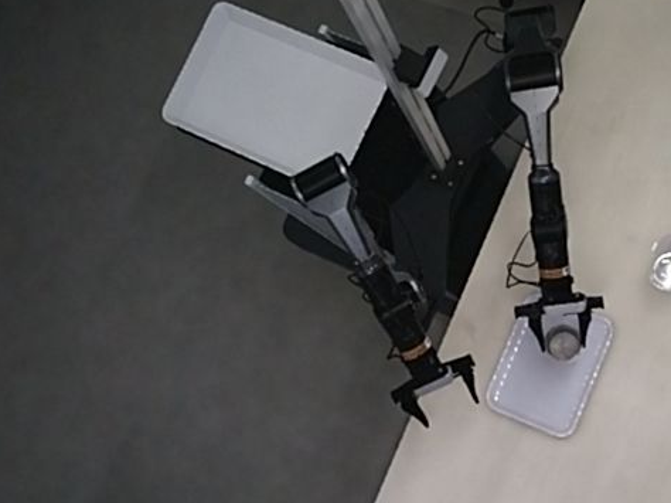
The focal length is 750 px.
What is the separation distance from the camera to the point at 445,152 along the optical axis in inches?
59.90

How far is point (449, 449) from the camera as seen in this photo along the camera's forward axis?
4.927 ft

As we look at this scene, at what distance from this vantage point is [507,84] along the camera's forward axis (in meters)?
1.253

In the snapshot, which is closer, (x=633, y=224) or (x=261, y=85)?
(x=633, y=224)

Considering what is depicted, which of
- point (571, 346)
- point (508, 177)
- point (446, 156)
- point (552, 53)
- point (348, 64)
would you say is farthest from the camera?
point (508, 177)

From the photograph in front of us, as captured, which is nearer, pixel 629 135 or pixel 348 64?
pixel 629 135

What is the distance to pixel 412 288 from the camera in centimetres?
141.4

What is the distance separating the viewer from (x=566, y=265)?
4.259ft

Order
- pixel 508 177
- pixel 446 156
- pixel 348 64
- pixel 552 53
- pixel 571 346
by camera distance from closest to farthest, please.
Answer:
1. pixel 552 53
2. pixel 571 346
3. pixel 446 156
4. pixel 348 64
5. pixel 508 177

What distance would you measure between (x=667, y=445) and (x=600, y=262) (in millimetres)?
395

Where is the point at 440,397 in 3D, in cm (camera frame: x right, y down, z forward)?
(21.7, 30.2, 153.5)

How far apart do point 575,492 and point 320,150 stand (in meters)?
0.921

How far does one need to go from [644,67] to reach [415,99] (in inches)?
24.01

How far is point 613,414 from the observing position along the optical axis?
1.413 meters

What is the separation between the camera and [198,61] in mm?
1862

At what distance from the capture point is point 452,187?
1602 mm

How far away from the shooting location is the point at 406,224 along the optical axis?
161.9 cm

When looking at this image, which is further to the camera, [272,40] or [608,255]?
[272,40]

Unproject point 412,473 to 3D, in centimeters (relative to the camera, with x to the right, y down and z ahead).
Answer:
(15.6, 45.8, 151.4)

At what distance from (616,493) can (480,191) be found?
0.848 meters

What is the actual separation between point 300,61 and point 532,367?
869mm

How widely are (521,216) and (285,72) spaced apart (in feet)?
2.088

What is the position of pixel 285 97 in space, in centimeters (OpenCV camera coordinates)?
(-10.5, -34.2, 179.6)
